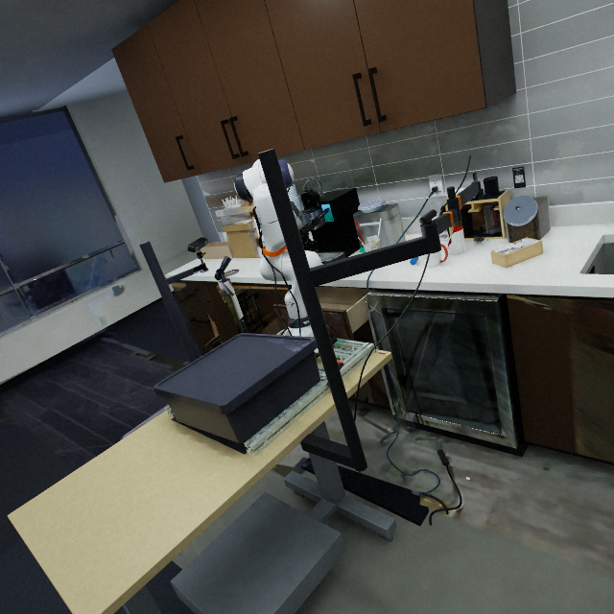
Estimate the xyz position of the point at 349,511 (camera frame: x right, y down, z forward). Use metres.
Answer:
(0.180, 0.862, 1.939)

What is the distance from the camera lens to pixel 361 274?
2.236m

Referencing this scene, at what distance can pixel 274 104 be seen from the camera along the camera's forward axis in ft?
7.737

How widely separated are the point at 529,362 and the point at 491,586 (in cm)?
82.1

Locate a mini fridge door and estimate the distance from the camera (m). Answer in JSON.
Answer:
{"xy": [430, 376], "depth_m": 2.122}

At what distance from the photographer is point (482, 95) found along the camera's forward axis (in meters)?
1.725

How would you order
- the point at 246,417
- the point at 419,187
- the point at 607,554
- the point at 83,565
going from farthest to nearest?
the point at 419,187
the point at 607,554
the point at 246,417
the point at 83,565

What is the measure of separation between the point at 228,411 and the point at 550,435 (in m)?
1.401

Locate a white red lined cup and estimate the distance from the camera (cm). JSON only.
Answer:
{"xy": [458, 232], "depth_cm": 206.6}

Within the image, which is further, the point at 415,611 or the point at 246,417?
the point at 415,611

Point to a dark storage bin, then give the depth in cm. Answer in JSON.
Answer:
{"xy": [251, 393], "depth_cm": 135.4}

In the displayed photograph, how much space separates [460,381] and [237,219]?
1748 millimetres

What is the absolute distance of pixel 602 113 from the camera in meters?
1.806

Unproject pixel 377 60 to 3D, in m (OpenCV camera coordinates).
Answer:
(0.293, -1.023, 1.916)

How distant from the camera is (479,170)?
2212 millimetres

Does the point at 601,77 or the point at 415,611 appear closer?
the point at 415,611

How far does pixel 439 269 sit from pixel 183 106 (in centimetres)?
187.2

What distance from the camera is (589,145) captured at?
1.883 meters

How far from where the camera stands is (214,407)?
1.323 m

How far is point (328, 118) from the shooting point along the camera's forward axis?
219.6cm
